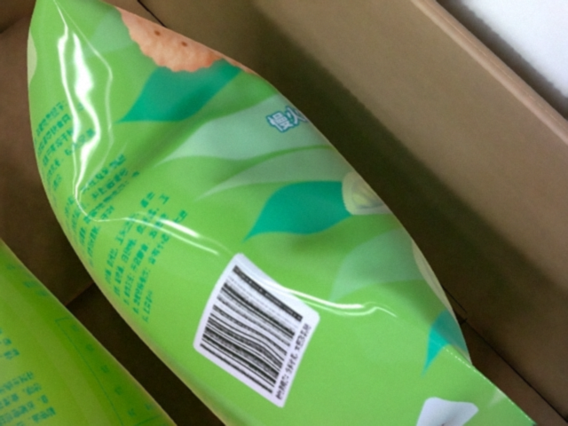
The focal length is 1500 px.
The estimated depth of the green snack bag at 185,237 from the camera is 40.0 centimeters.
From the green snack bag at 185,237 to point 172,340 it is 3.5 centimeters.
Along the camera's viewing axis, point 475,136 is 41.8 centimeters out.
Point 398,301 appears at a camera distance of 37.4 centimeters.
Measured from the camera, the farther of point 151,213 and point 397,212 is point 397,212.
From the viewpoint of this photo, point 334,324 is 38.1 centimeters away.
The range from the camera to point 172,340 is 41.9 centimeters.
The range from the camera to point 413,77 is 42.4 centimeters.
